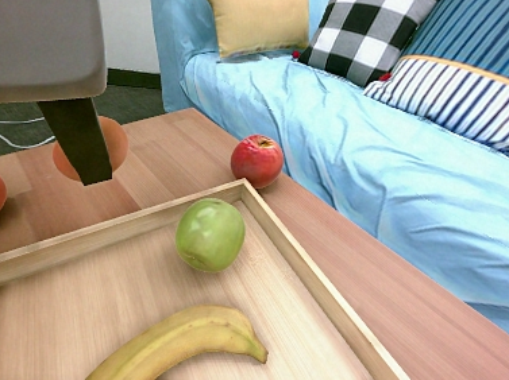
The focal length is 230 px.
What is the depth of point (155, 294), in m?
0.231
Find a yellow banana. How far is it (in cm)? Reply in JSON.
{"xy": [168, 334], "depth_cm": 17.8}
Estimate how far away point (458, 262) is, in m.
0.452
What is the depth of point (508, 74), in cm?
58.1
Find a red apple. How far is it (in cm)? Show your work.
Location: (263, 163)
Edges: (234, 149), (280, 172)
Apparent size = sqrt((280 - 234)**2 + (172 - 149)**2) = 51 px
True size ~ 7.3 cm
Distance from the camera = focal length * true size / apparent size = 230 * 7.3 / 51 = 32.9 cm
